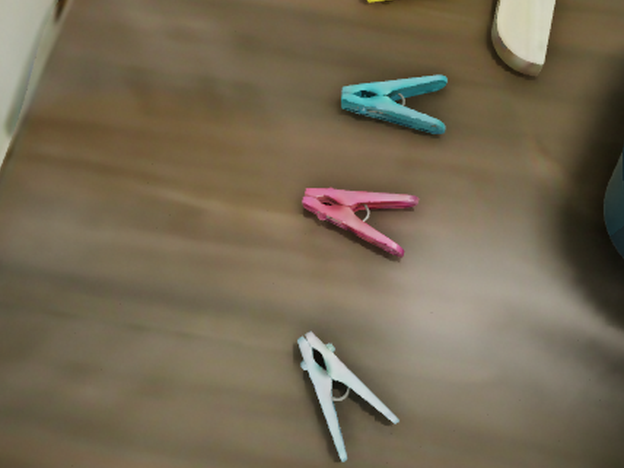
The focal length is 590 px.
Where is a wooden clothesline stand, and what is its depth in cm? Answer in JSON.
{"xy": [525, 19], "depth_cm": 31.8}
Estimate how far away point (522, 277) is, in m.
0.289
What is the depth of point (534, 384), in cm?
27.4
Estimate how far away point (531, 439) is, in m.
0.266
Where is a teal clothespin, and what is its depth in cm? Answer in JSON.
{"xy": [371, 98], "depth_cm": 30.3}
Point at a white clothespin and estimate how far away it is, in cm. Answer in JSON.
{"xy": [336, 368], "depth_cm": 26.2}
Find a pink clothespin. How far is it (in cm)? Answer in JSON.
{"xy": [347, 201], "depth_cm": 28.6}
